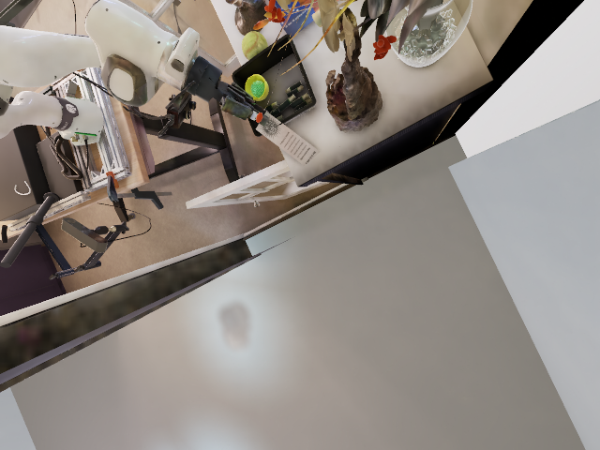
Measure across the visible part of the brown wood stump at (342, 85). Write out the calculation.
Real span: about 9.5 cm
Endpoints: (326, 91), (372, 75)
Apparent span = sqrt((372 - 326)^2 + (91 - 75)^2) = 49 px
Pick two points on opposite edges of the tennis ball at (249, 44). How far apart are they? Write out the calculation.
Real span: about 5.9 cm
Endpoints: (242, 50), (263, 35)
Apparent span = sqrt((263 - 242)^2 + (50 - 35)^2) = 26 px
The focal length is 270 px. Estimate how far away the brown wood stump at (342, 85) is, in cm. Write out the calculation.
Depth = focal length * real span / apparent span = 270 * 9.5 / 49 = 52.3 cm
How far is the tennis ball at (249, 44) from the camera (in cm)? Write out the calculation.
Depth = focal length * real span / apparent span = 270 * 5.9 / 26 = 61.3 cm
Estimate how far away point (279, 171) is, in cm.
84.6
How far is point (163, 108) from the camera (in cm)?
214.3
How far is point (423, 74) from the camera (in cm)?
57.4
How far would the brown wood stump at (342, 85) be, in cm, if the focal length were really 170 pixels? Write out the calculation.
Depth = focal length * real span / apparent span = 170 * 9.5 / 49 = 33.0 cm
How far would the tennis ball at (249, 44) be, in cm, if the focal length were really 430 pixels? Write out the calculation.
Depth = focal length * real span / apparent span = 430 * 5.9 / 26 = 97.6 cm
